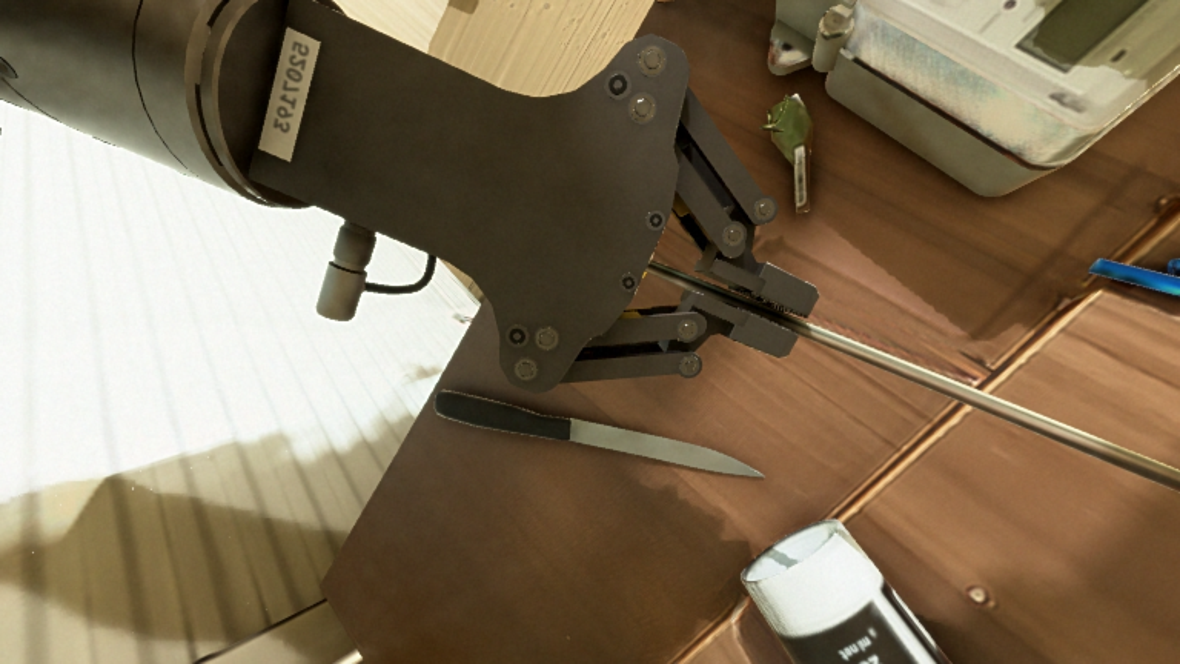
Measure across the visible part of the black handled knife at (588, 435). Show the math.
Physical span ≈ 22.5 cm
Edges: (434, 402), (762, 474)
Apparent span = sqrt((762 - 434)^2 + (474 - 402)^2) = 336 px
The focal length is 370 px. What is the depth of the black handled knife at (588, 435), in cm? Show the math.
Distance from the camera = focal length * physical span / apparent span = 370 * 22.5 / 336 = 24.8 cm
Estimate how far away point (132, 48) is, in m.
0.07
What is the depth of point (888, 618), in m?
0.14
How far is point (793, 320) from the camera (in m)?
0.11
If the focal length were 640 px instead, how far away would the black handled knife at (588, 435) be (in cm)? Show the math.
Distance from the camera = focal length * physical span / apparent span = 640 * 22.5 / 336 = 42.9 cm
